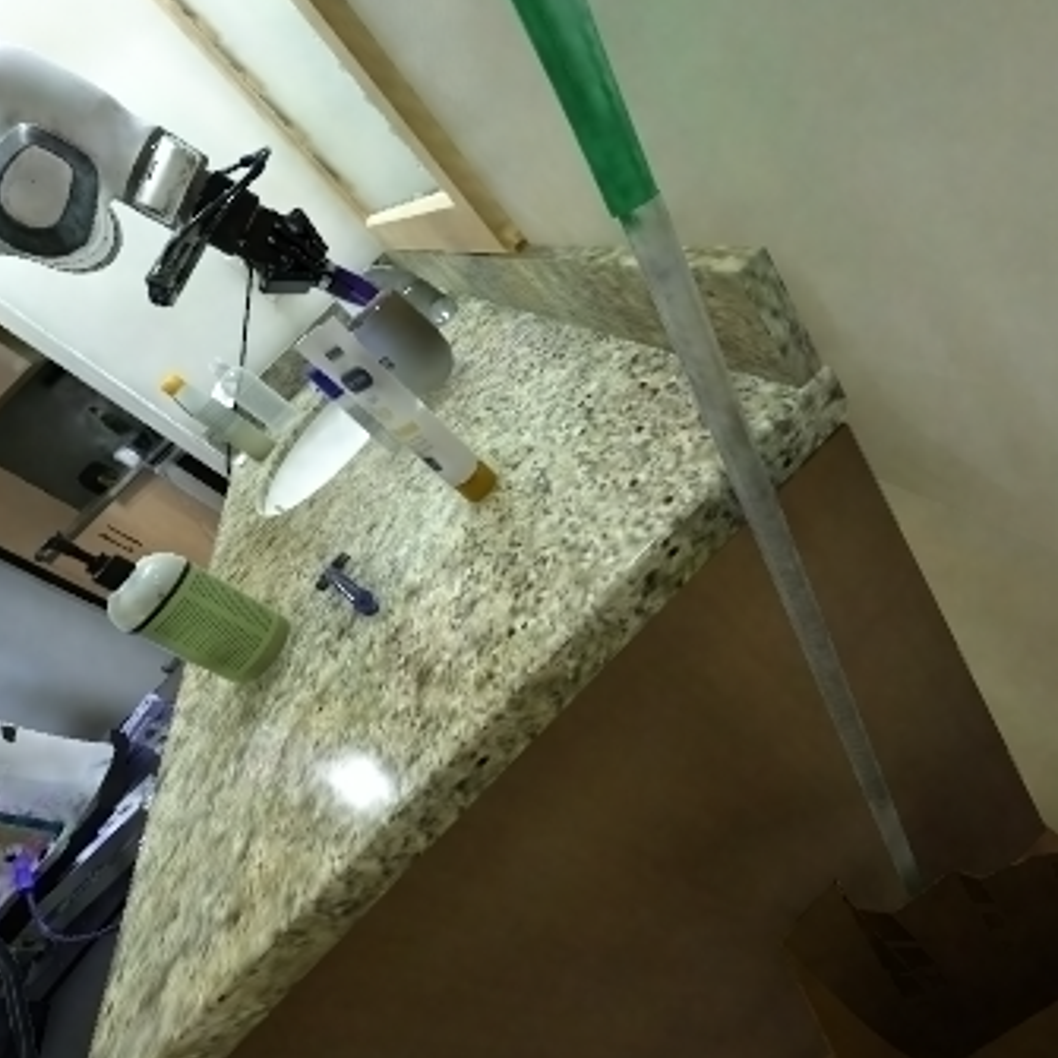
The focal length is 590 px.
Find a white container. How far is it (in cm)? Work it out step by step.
Position in the image: (424, 431)
Edge pixels: (312, 331), (467, 478)
Apparent span = √((467 − 312)² + (478 − 331)²) = 214 px
True span ≈ 14.1 cm
Depth = focal length × true span ÷ apparent span = 590 × 14.1 ÷ 214 = 38.9 cm
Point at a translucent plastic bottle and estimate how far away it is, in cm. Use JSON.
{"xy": [279, 418], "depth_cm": 108.7}
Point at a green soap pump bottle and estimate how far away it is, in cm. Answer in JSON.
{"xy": [143, 607], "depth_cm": 44.1}
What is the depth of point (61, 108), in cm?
54.2
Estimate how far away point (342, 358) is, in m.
0.384
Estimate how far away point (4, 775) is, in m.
0.641
